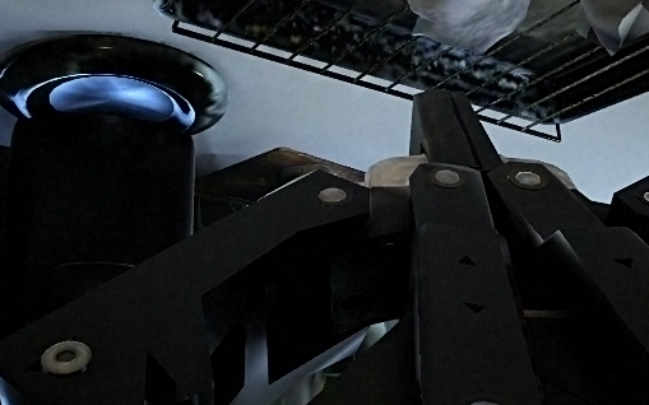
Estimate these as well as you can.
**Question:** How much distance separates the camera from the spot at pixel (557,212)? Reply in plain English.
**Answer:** Estimated at 11.9 cm.

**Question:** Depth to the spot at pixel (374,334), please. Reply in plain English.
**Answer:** About 73.2 cm.

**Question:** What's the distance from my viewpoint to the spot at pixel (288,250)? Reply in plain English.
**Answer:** 11.1 cm or so.

